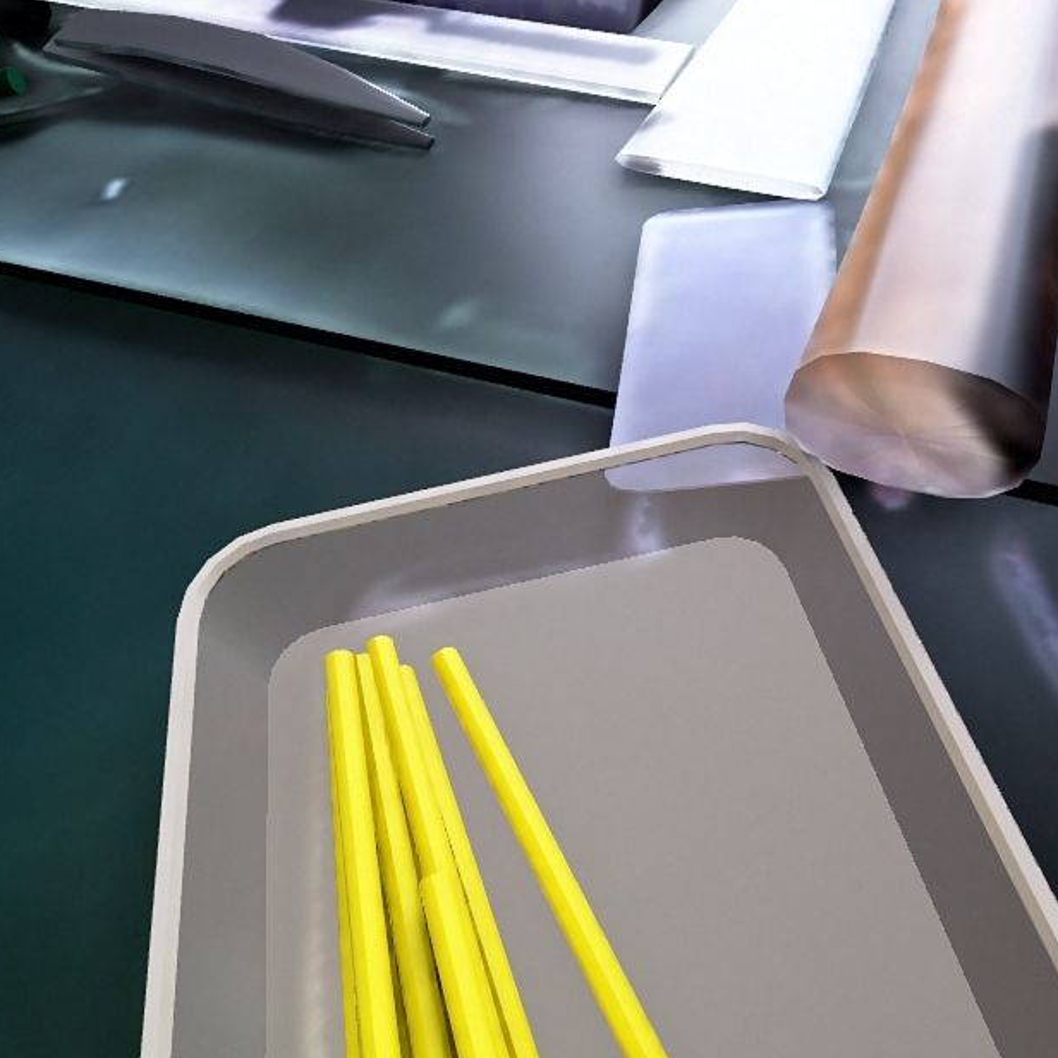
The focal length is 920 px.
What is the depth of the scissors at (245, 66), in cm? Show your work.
True size: about 1.7 cm
Edge pixels: (235, 109), (254, 32)
Apparent size = sqrt((254 - 235)^2 + (109 - 32)^2) = 79 px
Depth = focal length * true size / apparent size = 920 * 1.7 / 79 = 19.8 cm
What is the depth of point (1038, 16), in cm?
13.7
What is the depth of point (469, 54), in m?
0.198
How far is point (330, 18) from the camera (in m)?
0.214
